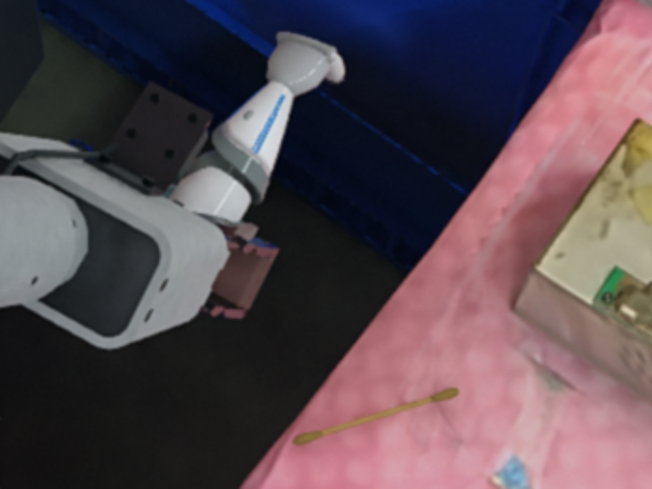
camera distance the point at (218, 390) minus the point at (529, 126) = 2.1 feet
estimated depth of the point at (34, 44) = 4.4 feet
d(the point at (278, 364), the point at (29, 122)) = 1.0 feet
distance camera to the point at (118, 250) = 1.9 feet
